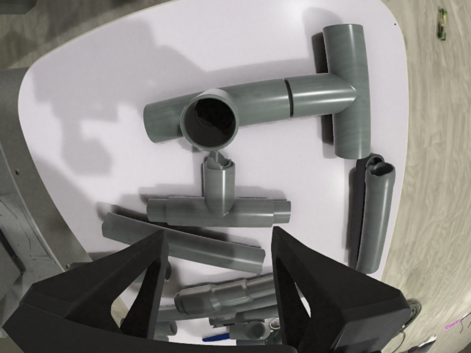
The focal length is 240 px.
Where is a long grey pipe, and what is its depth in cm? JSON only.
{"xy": [254, 257], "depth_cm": 22.5}
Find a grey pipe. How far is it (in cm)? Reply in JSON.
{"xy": [376, 198], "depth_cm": 18.4}
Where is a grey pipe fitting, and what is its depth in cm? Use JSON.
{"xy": [220, 116], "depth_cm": 18.3}
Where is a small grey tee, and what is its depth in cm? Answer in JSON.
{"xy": [189, 211], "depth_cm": 19.9}
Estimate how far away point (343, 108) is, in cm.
15.9
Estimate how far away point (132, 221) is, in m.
0.219
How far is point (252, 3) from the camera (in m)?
0.153
